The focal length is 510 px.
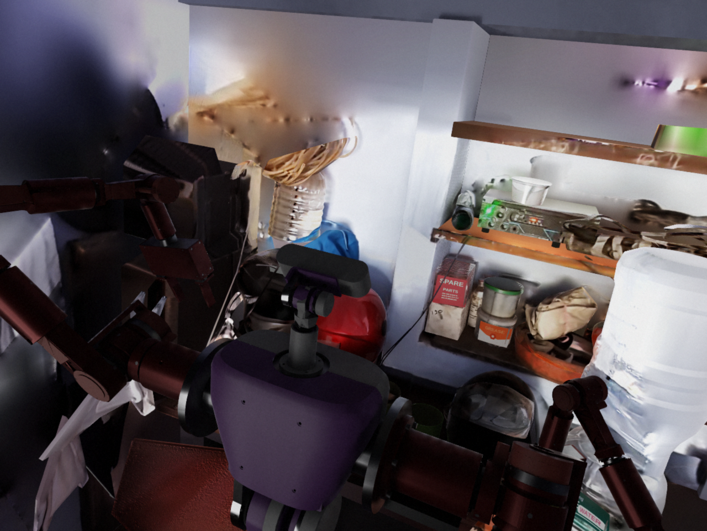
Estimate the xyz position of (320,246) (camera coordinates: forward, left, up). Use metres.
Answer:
(1.513, 0.098, 0.057)

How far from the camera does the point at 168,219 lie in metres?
1.122

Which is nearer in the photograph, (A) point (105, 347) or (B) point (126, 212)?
(A) point (105, 347)

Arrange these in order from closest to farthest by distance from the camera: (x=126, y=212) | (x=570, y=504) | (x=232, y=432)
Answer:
(x=570, y=504) → (x=232, y=432) → (x=126, y=212)

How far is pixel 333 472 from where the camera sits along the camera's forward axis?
754 mm

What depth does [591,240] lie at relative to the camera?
135.3 centimetres

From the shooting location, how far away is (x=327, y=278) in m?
0.772

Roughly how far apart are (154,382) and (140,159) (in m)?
0.800

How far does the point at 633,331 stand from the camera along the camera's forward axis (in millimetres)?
1011

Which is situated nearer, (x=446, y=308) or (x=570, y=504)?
(x=570, y=504)

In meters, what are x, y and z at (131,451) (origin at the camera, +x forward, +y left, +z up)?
(1.591, 0.696, -0.581)

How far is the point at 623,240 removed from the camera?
52.54 inches

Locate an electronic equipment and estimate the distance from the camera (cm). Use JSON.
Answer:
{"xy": [505, 219], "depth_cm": 141.5}

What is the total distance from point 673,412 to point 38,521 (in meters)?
1.340

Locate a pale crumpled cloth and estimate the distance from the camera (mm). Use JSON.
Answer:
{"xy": [63, 473], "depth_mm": 1199}

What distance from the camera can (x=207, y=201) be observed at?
1.451 meters

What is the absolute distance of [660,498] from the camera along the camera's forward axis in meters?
1.060

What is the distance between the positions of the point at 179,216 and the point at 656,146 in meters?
1.232

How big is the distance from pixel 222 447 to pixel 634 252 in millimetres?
1789
